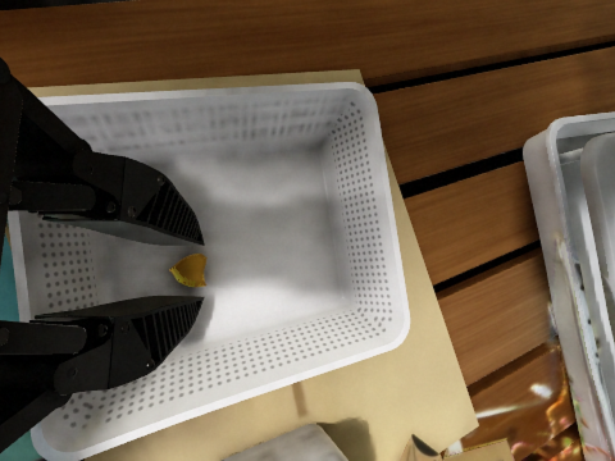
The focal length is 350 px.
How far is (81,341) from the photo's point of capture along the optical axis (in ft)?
0.335

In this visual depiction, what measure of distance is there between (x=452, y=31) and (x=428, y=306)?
0.675 ft

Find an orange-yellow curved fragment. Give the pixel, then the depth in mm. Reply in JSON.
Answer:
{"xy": [186, 270], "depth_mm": 184}

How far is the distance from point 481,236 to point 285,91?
0.581 feet

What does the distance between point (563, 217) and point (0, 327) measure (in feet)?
0.966

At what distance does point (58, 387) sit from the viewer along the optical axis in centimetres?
9.5

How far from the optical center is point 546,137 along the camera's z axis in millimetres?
241

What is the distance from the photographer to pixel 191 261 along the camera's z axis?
0.186 meters

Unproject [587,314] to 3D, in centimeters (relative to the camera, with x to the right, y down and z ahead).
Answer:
(19.7, 5.9, 23.6)

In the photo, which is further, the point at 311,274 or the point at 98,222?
the point at 311,274

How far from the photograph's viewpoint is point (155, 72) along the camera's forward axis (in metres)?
0.201

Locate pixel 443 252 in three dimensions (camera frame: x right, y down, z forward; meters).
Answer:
(0.097, 0.016, 0.244)

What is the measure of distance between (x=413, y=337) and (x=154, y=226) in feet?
0.574

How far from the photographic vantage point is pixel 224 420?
0.647 ft

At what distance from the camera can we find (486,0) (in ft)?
0.887

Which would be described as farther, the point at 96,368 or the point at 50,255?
the point at 50,255

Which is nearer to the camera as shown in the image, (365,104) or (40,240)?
(40,240)

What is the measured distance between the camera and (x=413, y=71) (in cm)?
24.9
